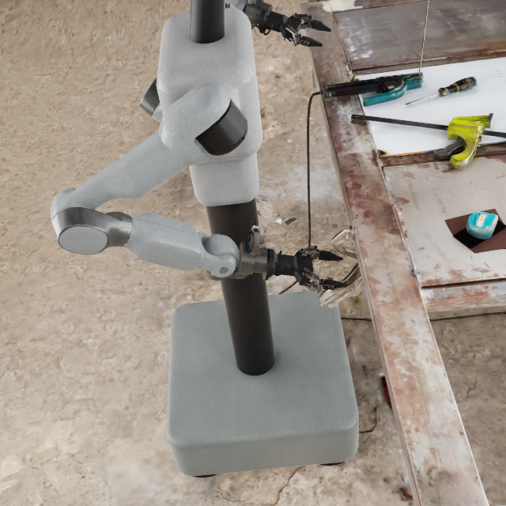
i wonder if the teal tape measure is wider than 0.037 meters
A. Yes
B. No
Answer: A
